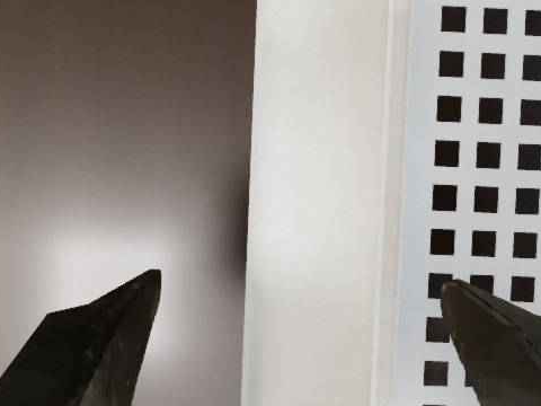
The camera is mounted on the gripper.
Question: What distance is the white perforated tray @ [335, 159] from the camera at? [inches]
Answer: 4.1

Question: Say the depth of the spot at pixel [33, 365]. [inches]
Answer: 3.3

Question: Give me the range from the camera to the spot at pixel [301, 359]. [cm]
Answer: 10.5

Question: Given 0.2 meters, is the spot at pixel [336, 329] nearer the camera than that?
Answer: yes

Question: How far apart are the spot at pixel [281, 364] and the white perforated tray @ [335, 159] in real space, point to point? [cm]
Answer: 3.6

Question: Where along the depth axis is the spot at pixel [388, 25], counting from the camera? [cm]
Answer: 10.3

